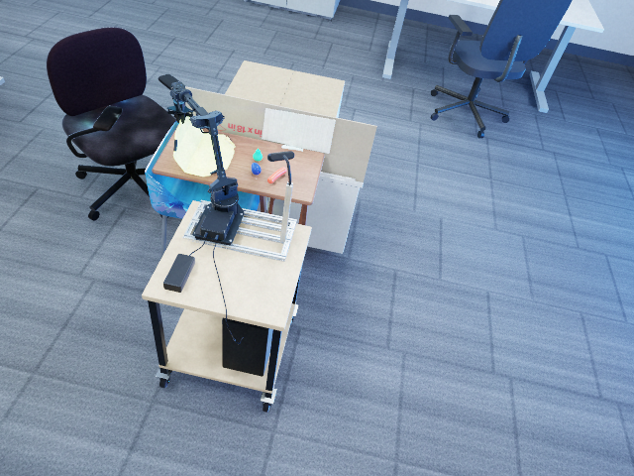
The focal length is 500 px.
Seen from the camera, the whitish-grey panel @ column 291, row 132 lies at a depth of 2.2 m.
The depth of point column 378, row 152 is 3.4 m.
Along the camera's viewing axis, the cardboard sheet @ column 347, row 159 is 2.2 m out.
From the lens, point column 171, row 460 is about 1.9 m away.
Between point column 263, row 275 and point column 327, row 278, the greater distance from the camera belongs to point column 327, row 278.
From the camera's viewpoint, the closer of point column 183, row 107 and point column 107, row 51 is point column 183, row 107.
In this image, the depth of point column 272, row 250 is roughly 1.8 m.
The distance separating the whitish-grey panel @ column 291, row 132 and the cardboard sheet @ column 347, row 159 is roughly 0.3 m.
